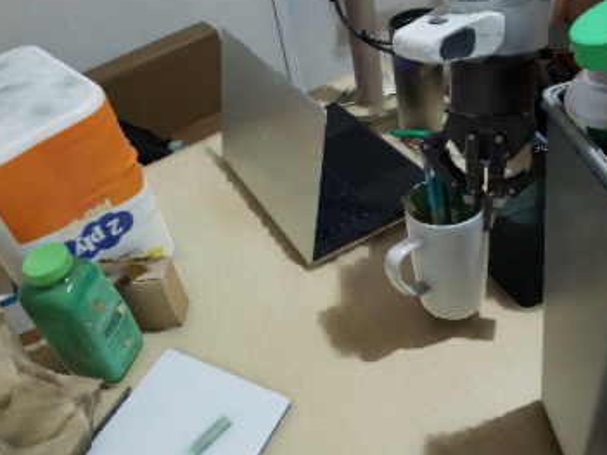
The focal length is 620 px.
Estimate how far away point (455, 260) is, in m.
0.65
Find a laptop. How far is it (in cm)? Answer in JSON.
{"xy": [338, 173], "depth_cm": 98.1}
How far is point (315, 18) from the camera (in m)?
2.11
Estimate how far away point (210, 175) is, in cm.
109.5
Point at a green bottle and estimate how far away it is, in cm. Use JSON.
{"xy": [92, 317], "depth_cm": 72.3}
